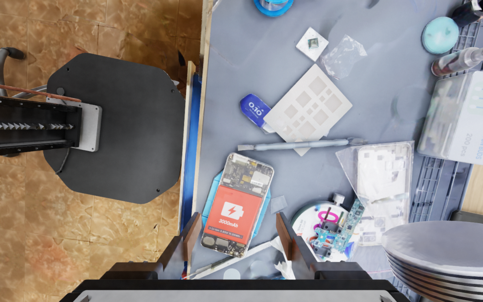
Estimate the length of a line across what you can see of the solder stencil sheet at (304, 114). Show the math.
Actual size ≈ 10.4 cm
Opposite edges: (282, 137), (334, 84)
Size in the image = √((334 − 282)² + (137 − 84)²) = 74 px
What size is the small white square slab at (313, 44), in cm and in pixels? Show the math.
Actual size ≈ 3.4 cm
Opposite edges: (302, 37), (322, 51)
Size in the image = √((322 − 302)² + (51 − 37)²) = 24 px
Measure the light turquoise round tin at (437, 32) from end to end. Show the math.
Actual size ≈ 4.7 cm
Opposite edges: (428, 23), (452, 47)
Size in the image = √((452 − 428)² + (47 − 23)²) = 34 px
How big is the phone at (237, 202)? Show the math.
Actual size ≈ 15.3 cm
Opposite edges: (221, 252), (252, 159)
Size in the image = √((252 − 221)² + (252 − 159)²) = 98 px
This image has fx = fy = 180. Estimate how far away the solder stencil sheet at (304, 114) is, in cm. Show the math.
Depth = focal length × actual size ÷ size in the image = 180 × 10.4 ÷ 74 = 25.3 cm
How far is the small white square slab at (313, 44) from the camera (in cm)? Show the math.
Depth = focal length × actual size ÷ size in the image = 180 × 3.4 ÷ 24 = 25.5 cm
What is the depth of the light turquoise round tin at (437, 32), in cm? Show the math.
Depth = focal length × actual size ÷ size in the image = 180 × 4.7 ÷ 34 = 24.9 cm
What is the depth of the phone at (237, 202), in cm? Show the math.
Depth = focal length × actual size ÷ size in the image = 180 × 15.3 ÷ 98 = 28.1 cm
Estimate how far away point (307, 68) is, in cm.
25.4
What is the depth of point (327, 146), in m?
0.27
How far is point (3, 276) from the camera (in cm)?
111.4
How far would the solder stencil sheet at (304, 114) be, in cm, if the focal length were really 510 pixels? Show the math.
Depth = focal length × actual size ÷ size in the image = 510 × 10.4 ÷ 74 = 71.7 cm
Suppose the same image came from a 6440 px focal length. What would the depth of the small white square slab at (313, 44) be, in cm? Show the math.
Depth = focal length × actual size ÷ size in the image = 6440 × 3.4 ÷ 24 = 912.3 cm
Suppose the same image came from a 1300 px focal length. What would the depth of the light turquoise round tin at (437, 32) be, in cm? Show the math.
Depth = focal length × actual size ÷ size in the image = 1300 × 4.7 ÷ 34 = 179.7 cm
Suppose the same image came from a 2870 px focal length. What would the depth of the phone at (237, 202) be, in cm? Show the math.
Depth = focal length × actual size ÷ size in the image = 2870 × 15.3 ÷ 98 = 448.1 cm
